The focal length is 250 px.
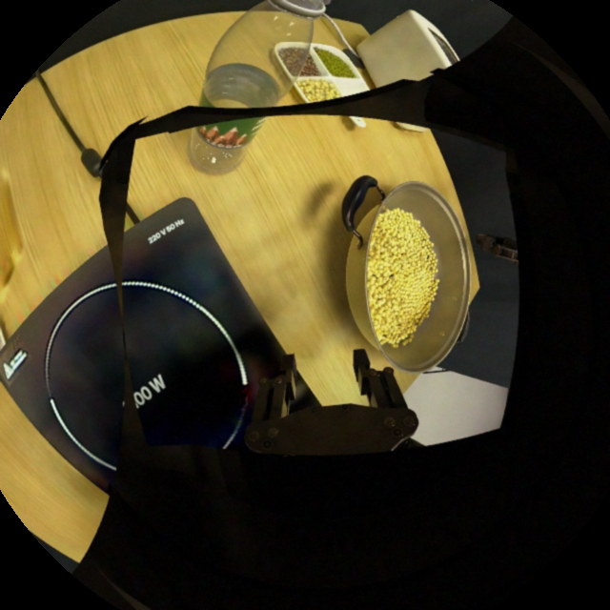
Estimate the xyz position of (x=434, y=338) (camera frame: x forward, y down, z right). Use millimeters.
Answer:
(389, 59, 227)

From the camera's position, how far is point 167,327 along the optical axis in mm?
190

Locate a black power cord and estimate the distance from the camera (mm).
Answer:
(89,162), 146 mm

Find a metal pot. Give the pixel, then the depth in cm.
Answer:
[424,199], 33.2 cm

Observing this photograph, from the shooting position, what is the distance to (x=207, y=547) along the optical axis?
0.011 metres

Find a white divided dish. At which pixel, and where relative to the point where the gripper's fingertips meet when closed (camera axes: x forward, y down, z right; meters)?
(352, 86), offset (0.132, -0.430, 0.070)

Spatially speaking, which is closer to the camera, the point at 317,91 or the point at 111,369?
the point at 111,369

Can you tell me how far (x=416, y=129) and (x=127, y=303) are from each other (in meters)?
0.548

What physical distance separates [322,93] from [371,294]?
0.326 m

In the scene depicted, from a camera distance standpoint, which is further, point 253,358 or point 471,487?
point 253,358

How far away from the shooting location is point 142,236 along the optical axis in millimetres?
171

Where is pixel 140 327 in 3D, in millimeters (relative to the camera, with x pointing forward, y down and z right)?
(178, 19, -141)

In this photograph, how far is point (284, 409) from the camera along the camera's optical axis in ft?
0.453

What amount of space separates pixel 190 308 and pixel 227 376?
0.073m

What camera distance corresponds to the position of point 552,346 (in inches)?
0.43

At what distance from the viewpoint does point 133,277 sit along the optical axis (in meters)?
0.171

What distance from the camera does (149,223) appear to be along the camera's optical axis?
17.2cm

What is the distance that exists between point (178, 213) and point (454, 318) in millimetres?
444

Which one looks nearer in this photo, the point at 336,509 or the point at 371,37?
the point at 336,509

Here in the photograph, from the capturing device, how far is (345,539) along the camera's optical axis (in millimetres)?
11
